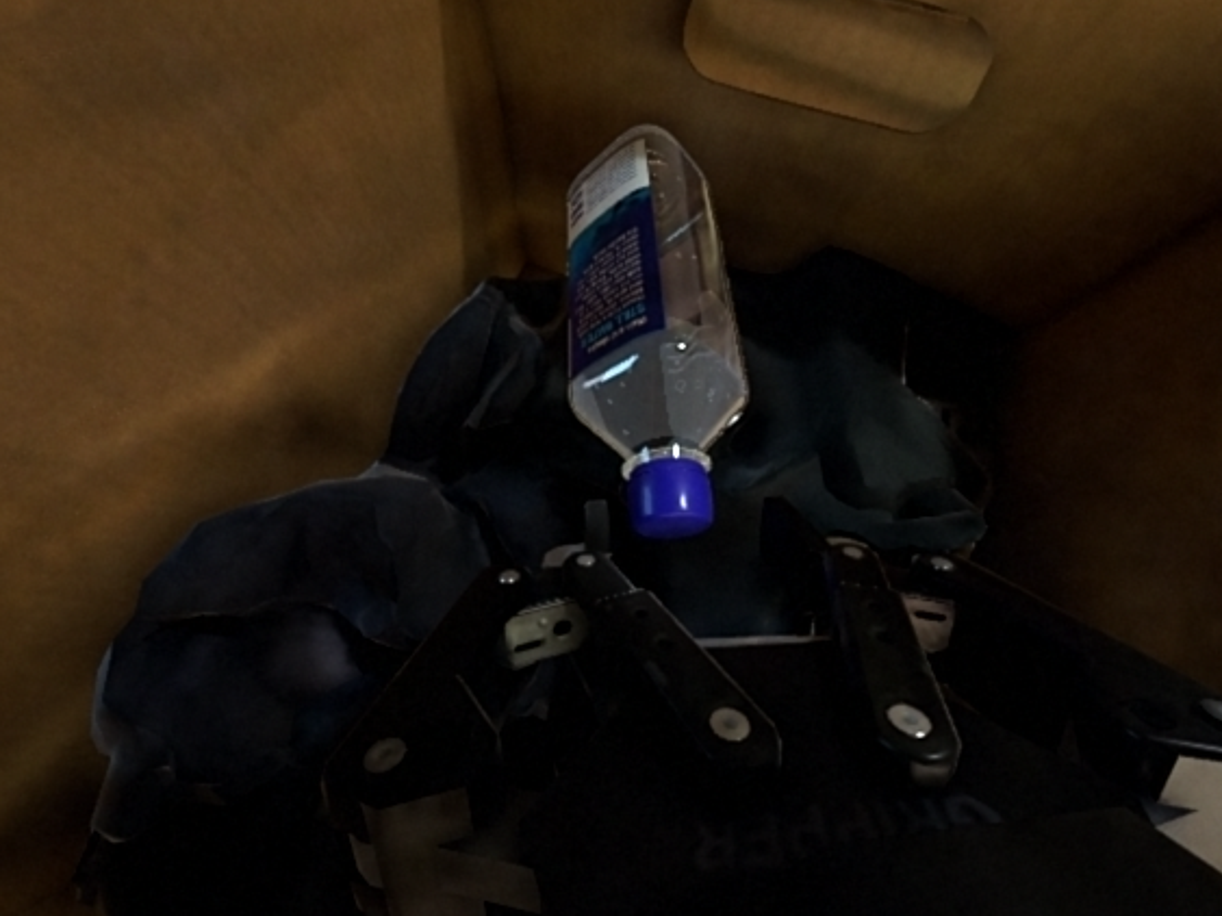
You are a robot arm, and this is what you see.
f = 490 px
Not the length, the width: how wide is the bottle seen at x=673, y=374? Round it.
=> roughly 7 cm
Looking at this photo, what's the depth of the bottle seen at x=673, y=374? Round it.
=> 17 cm, roughly.
